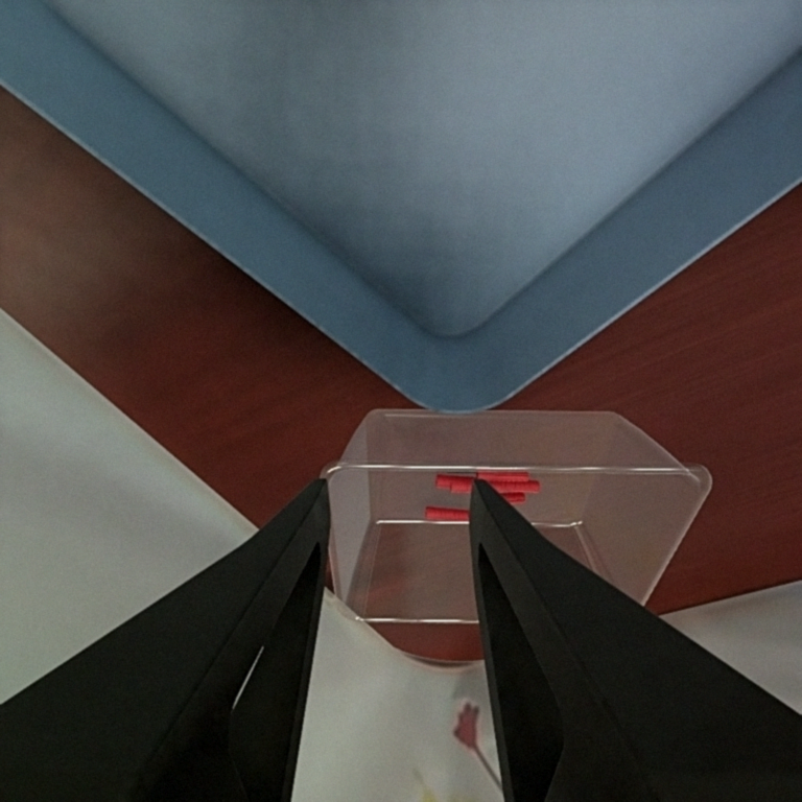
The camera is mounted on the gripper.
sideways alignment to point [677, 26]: right: 7.7 centimetres
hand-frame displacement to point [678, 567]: right: 16.7 centimetres, then down: 15.4 centimetres, then forward: 10.9 centimetres
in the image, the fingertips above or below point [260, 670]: above
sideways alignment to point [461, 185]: right: 2.0 centimetres
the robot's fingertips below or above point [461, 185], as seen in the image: below
